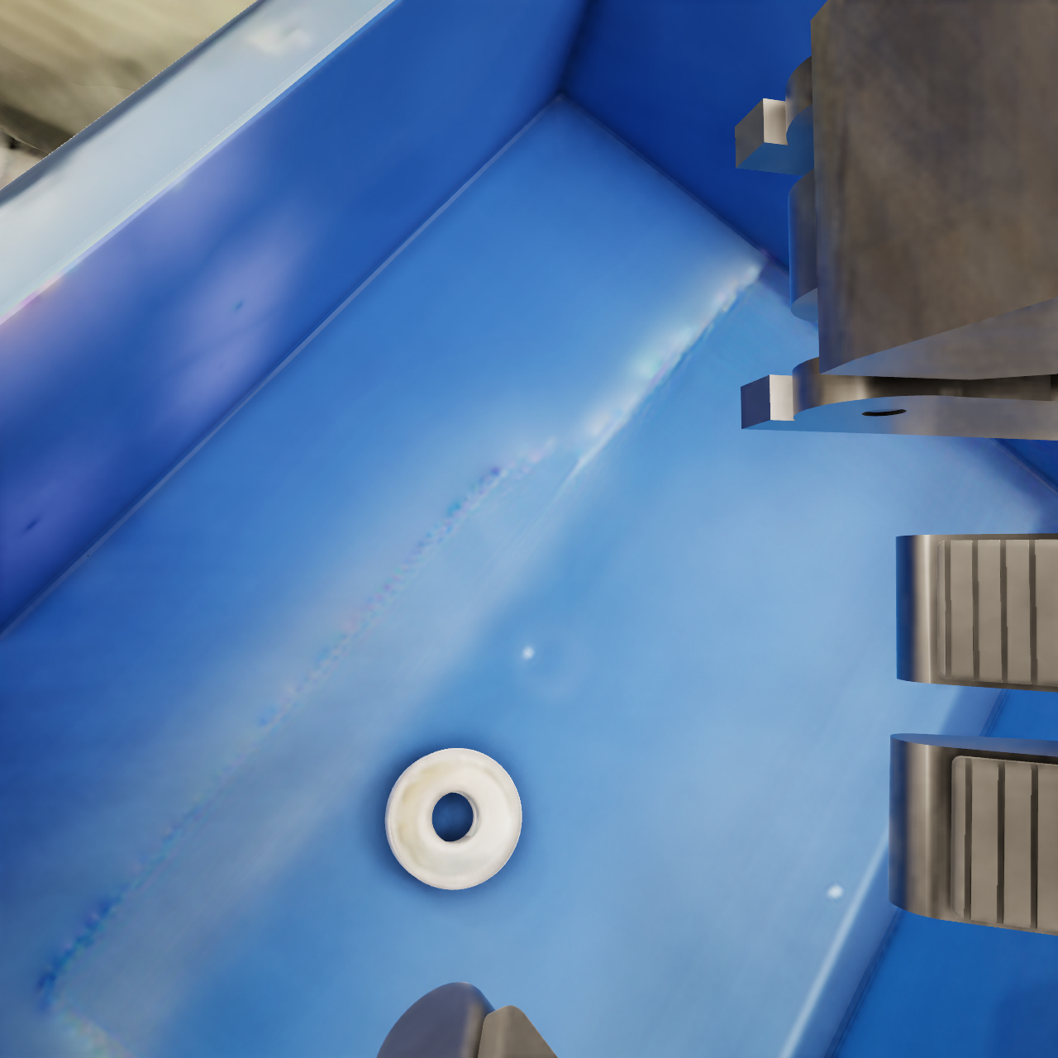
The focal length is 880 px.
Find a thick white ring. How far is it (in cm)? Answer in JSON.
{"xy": [481, 847], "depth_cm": 24.2}
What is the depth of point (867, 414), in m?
0.064
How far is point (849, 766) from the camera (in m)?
0.290
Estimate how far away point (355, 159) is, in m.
0.232
